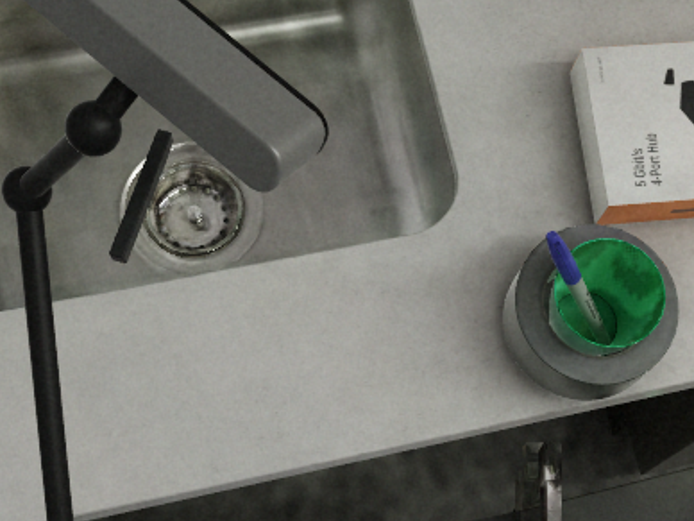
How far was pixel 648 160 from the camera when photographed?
3.356 ft

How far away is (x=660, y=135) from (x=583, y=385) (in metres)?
0.20

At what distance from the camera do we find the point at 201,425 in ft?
3.22

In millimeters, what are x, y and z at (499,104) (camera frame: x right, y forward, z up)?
(116, 1074, 118)

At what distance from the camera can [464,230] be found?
1041 millimetres

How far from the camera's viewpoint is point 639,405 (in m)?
1.74

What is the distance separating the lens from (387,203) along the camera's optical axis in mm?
1206

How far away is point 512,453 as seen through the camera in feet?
6.15

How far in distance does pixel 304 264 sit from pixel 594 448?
96.7 cm

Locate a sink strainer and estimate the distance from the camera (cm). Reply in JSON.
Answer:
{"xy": [199, 213], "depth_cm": 120.7}

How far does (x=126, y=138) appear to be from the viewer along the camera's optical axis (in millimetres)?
1208

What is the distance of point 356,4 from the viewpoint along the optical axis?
49.16 inches

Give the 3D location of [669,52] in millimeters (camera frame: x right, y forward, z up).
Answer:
(241, 1052, 155)
